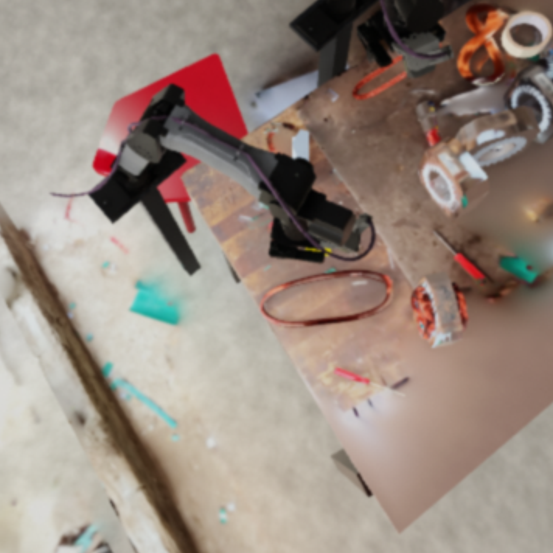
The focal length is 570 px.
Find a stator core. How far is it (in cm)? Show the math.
Location: (446, 171)
Edge pixels: (429, 147), (475, 207)
Apparent size = sqrt((475 - 429)**2 + (207 - 147)**2) = 76 px
True size ~ 15.6 cm
Distance = focal length * true size / apparent size = 570 * 15.6 / 76 = 117.0 cm
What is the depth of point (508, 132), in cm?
109.1
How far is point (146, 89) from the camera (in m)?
1.758
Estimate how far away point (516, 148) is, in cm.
115.3
